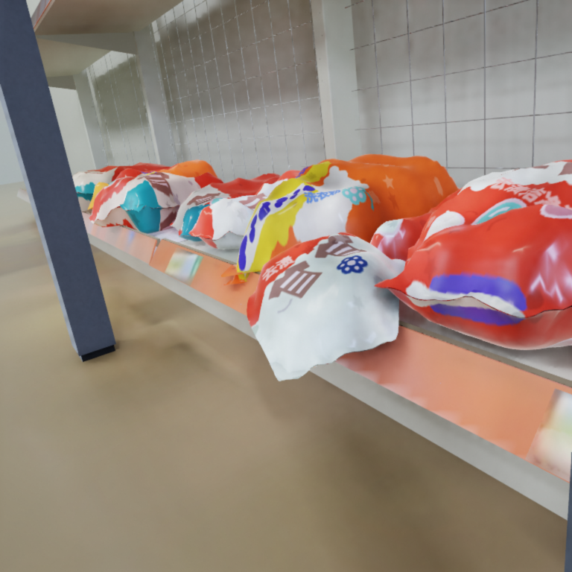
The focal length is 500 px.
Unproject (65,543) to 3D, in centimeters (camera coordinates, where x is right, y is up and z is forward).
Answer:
(-14.8, -17.2, 33.4)

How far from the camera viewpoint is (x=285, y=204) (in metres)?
0.499

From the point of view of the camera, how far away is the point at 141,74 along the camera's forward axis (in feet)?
4.977

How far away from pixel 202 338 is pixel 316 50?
0.521m

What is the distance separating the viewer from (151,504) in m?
0.358

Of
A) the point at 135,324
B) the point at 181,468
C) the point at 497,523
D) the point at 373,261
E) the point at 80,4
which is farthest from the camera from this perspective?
the point at 80,4

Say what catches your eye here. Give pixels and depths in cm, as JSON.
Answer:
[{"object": "packaged bag", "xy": [297, 327], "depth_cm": 33.6}]

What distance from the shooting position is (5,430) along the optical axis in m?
0.481

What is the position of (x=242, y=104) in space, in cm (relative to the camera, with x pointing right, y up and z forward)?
(-10.8, 44.9, 123.7)

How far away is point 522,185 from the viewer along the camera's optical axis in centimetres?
34.0

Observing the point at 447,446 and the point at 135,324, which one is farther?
the point at 135,324

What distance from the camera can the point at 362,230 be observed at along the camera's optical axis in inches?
18.85

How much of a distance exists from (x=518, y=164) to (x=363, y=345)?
0.486 m

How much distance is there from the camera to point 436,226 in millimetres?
349

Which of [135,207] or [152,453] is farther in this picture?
[135,207]

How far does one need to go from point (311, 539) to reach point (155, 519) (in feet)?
0.365

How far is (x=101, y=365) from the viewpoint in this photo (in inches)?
23.34

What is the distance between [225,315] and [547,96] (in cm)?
49.2
